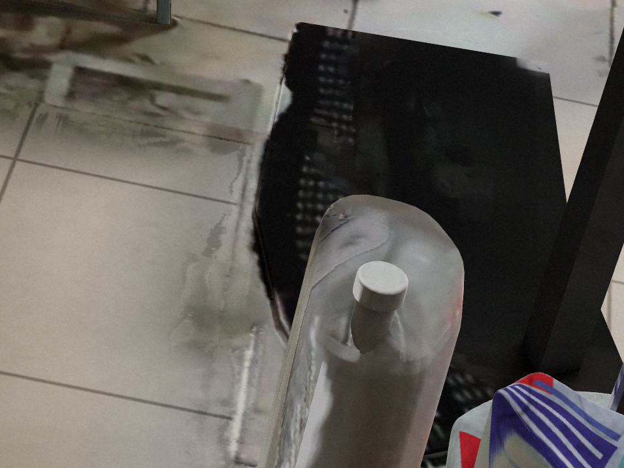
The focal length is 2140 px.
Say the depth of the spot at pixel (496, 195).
215 centimetres
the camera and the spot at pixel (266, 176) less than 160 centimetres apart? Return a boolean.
false
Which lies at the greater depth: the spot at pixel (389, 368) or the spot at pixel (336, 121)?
the spot at pixel (336, 121)
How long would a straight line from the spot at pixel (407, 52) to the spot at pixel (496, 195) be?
25 centimetres
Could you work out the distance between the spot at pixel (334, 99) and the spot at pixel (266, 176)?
16 centimetres
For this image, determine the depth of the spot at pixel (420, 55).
232 centimetres
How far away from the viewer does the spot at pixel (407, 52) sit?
232 centimetres
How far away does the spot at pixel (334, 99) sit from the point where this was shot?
223 centimetres
